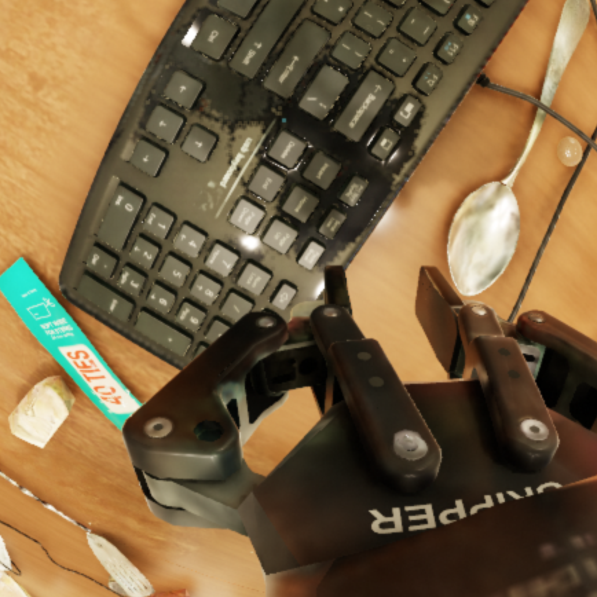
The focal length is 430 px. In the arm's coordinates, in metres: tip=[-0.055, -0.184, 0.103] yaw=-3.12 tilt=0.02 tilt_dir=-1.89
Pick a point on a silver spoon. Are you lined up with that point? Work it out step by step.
Silver spoon: at (493, 238)
Going straight down, the gripper lands at: (357, 236)
Error right in the picture ≈ 0.079 m
Error up in the picture ≈ 0.002 m
Picture right, in the arm's axes = (cos(yaw), sin(yaw)) = (cos(-3.12), sin(-3.12)) = (-1.000, -0.022)
Picture up, in the arm's axes = (-sin(yaw), cos(yaw)) = (0.022, -1.000)
Move = error right × picture right + error up × picture up = 0.079 × (-1.000, -0.022) + 0.002 × (0.022, -1.000) = (-0.079, -0.004) m
New position = tip + move = (-0.055, -0.184) + (-0.079, -0.004) = (-0.134, -0.188) m
Distance to move = √((-0.079)² + (-0.004)²) = 0.079 m
Lined up (within 0.02 m)? 0.079 ≥ 0.02, so no
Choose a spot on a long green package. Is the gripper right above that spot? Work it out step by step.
Long green package: at (57, 341)
Going straight down, the gripper lands at: (357, 236)
Error right in the picture ≈ -0.193 m
Error up in the picture ≈ -0.068 m
Picture right, in the arm's axes = (cos(yaw), sin(yaw)) = (cos(-3.12), sin(-3.12)) = (-1.000, -0.022)
Picture up, in the arm's axes = (-sin(yaw), cos(yaw)) = (0.022, -1.000)
Move = error right × picture right + error up × picture up = -0.193 × (-1.000, -0.022) + (-0.068) × (0.022, -1.000) = (0.192, 0.072) m
New position = tip + move = (-0.055, -0.184) + (0.192, 0.072) = (0.137, -0.112) m
Distance to move = √(0.192² + 0.072²) = 0.205 m
Lined up (within 0.02 m)? 0.205 ≥ 0.02, so no
